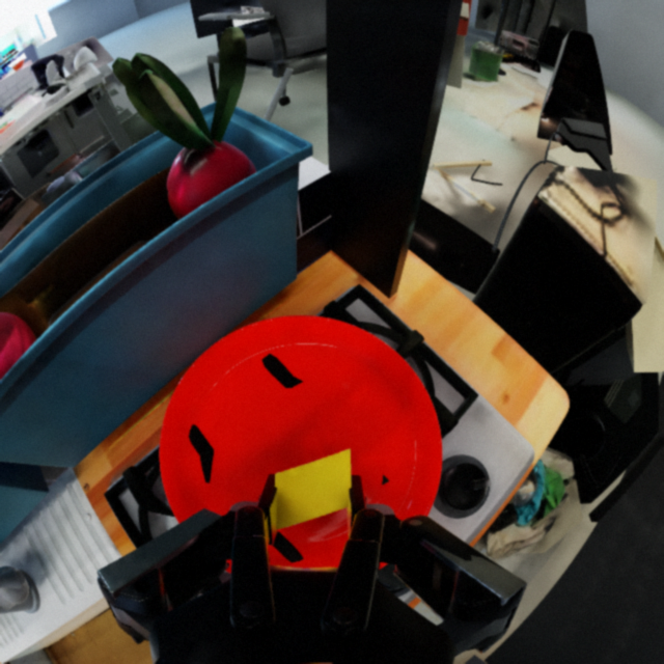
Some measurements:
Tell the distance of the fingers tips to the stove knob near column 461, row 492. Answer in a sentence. The gap between the jaw tips and the stove knob near column 461, row 492 is about 109 millimetres.
